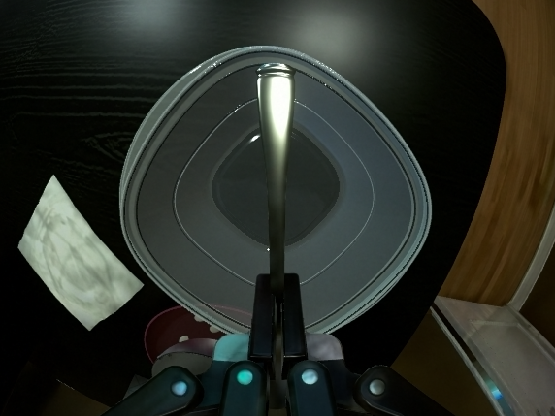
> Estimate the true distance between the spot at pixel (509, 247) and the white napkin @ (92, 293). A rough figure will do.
It comes to 1.74 metres.
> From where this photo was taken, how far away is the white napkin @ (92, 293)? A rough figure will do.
Its depth is about 0.25 metres.
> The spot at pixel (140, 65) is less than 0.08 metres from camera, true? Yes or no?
No
